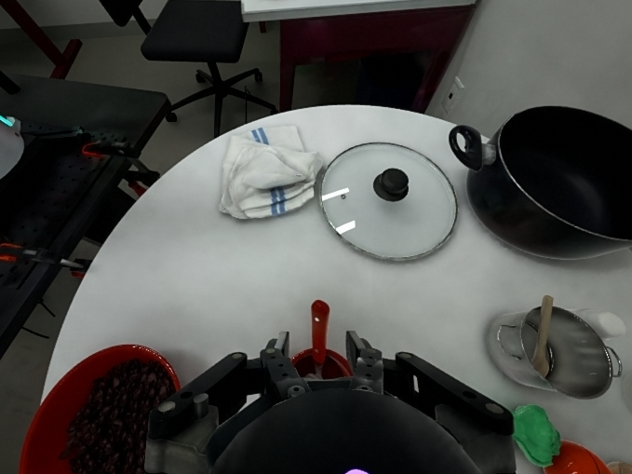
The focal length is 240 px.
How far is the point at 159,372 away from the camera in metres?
0.30

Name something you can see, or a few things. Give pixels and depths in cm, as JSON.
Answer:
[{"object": "glass pot lid", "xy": [410, 220], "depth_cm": 40.0}, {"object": "swivel chair", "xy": [219, 21], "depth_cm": 112.6}, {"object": "spoon", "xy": [319, 307], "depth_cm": 21.4}, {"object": "steel container", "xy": [584, 372], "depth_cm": 31.1}, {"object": "black pot", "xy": [577, 168], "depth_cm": 46.0}, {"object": "white towel", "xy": [273, 174], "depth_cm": 41.7}]

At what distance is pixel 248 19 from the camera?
71.1 cm

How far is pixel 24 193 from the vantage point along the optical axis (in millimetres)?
395

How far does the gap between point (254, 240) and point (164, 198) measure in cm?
19.5

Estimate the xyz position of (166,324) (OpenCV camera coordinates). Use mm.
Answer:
(-222, 127, 347)

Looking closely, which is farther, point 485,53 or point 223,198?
point 485,53

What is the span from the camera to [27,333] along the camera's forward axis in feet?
3.27

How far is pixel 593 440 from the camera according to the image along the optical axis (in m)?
0.32

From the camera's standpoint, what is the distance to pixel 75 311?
347 mm

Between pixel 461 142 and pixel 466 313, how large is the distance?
1.154 feet

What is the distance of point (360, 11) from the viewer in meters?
0.75

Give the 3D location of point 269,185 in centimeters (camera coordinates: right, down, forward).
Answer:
(-8.6, -9.3, 41.8)

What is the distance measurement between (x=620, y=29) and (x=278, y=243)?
0.83 m

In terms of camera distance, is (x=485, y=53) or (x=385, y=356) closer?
(x=385, y=356)

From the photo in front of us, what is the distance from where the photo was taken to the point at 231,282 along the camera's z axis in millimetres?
374

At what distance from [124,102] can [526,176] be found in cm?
84.6

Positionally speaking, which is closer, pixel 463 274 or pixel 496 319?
pixel 496 319
